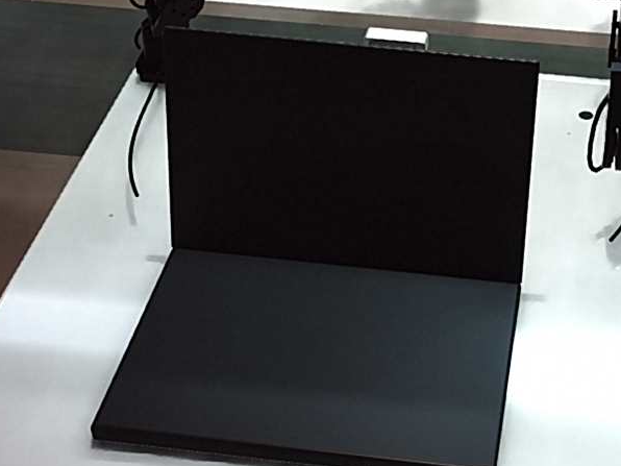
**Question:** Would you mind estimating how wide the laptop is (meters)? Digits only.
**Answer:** 0.38

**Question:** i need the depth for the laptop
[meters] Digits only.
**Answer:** 1.42

